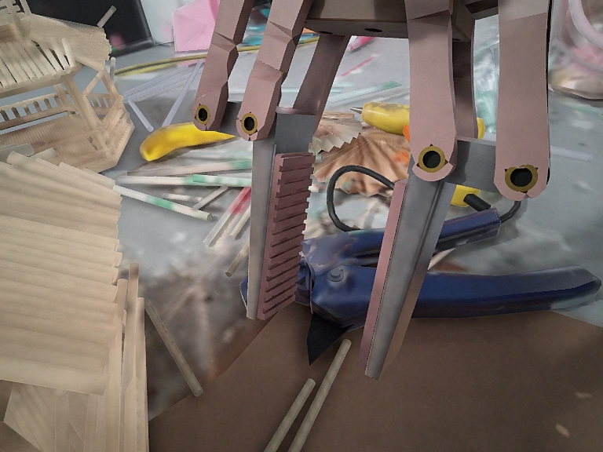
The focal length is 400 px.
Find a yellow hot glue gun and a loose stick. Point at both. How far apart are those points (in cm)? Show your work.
Yellow hot glue gun: pixel (385, 121), depth ≈ 35.9 cm
Loose stick: pixel (299, 444), depth ≈ 17.6 cm
Offset across the image ≈ 20.5 cm
Depth offset = 35.9 - 17.6 = 18.3 cm
Straight-line distance = √(offset across the image² + depth offset²) = √(20.5² + 18.3²) = 27.5 cm
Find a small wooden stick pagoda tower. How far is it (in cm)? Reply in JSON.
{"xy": [56, 51], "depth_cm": 34.1}
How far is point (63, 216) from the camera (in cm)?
15.0
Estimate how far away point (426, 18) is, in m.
0.086
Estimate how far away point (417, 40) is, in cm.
8.7
